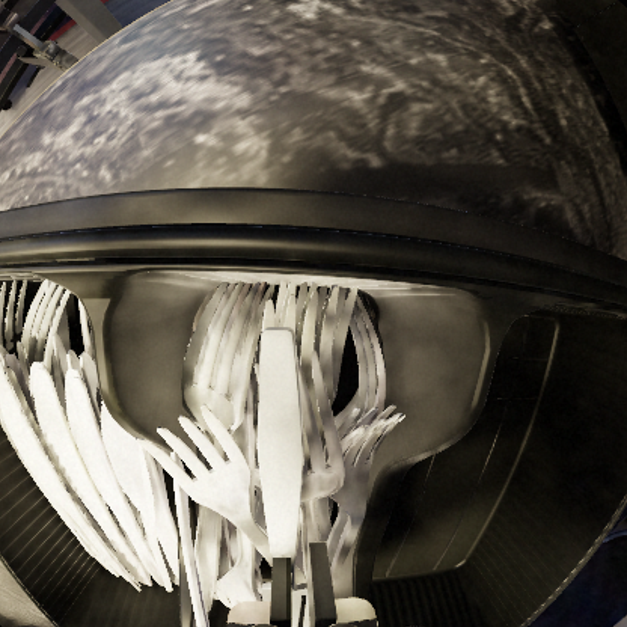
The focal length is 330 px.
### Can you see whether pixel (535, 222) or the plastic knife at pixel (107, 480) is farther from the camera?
The farther one is pixel (535, 222).

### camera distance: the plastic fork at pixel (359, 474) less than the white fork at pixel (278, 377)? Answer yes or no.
No

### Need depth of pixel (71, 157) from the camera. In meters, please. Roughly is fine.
0.11 meters, roughly.

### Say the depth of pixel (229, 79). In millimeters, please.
Close to 111 millimeters.

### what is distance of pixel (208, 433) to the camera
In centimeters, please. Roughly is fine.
It's 11 centimeters away.

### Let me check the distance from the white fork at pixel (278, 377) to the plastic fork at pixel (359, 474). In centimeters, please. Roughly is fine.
It comes to 7 centimeters.

